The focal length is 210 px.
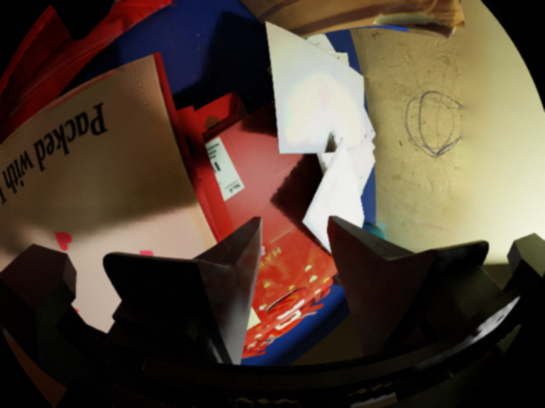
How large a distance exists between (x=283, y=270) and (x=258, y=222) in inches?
5.83

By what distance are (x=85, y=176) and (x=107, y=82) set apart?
53mm

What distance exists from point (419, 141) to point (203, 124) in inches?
11.65

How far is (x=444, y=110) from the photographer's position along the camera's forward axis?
18.2 cm

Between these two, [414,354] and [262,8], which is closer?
[414,354]

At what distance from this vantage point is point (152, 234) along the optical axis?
112mm

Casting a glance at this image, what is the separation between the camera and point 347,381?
0.93 inches

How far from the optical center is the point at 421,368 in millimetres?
25

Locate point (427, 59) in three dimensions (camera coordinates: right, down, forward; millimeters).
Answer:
(191, -178, 156)

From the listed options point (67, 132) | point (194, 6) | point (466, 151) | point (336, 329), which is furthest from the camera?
point (336, 329)

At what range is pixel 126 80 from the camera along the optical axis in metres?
0.076

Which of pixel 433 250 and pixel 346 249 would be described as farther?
pixel 346 249

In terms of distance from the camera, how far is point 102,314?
0.106 meters

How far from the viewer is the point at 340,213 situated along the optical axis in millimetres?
206

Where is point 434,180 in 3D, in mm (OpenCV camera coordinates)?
(261, -38, 258)

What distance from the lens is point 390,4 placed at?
0.071 metres

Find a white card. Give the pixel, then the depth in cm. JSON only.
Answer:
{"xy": [332, 92], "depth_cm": 17.1}

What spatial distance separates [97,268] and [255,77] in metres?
0.214
